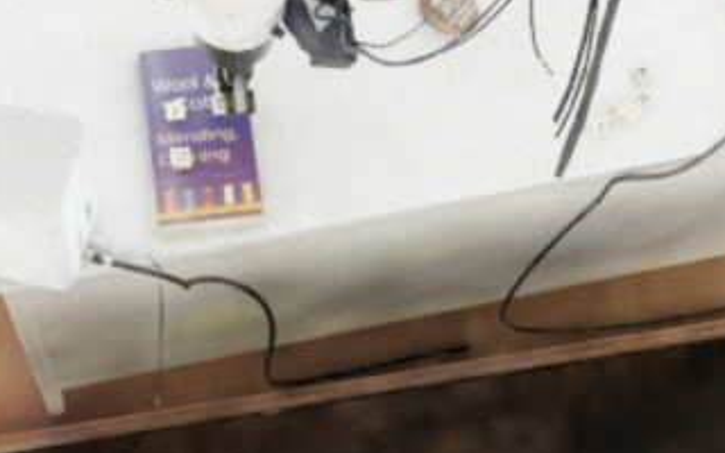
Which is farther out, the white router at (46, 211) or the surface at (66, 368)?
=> surface at (66, 368)
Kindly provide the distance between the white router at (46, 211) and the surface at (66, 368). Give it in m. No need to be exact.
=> 0.6
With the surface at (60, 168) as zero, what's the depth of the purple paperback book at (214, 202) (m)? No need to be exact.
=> 0.2
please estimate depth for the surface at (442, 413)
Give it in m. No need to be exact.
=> 2.1
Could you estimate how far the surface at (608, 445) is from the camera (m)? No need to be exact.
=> 2.1
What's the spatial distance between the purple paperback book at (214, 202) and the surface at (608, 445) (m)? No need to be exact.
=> 0.9
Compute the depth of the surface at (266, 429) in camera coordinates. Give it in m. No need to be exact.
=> 2.1
